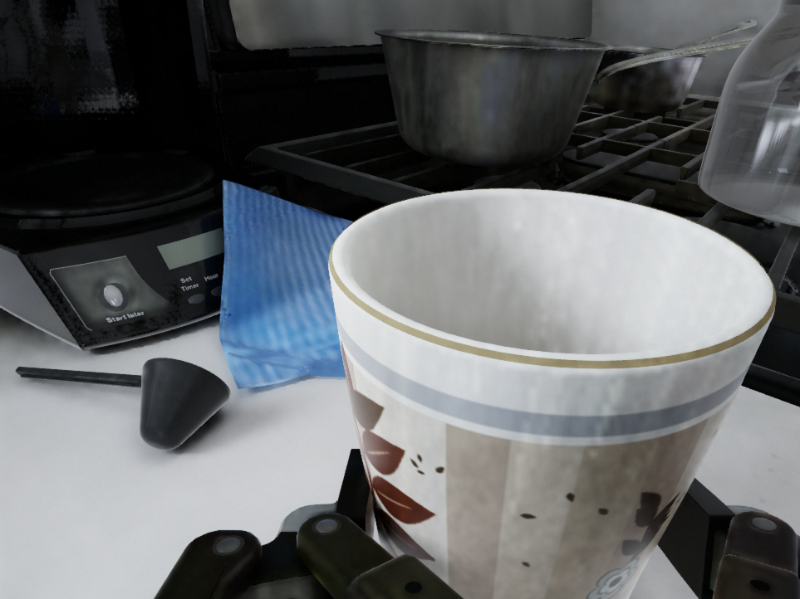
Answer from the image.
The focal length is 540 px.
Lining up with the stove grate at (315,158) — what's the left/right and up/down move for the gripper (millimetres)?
left: 109 millimetres and up: 114 millimetres
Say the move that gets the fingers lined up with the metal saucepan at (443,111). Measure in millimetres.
left: 1 millimetre and up: 146 millimetres
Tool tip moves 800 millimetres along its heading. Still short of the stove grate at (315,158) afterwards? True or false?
false
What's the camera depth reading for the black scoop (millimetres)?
208 millimetres
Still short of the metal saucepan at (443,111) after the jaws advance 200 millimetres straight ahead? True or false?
true
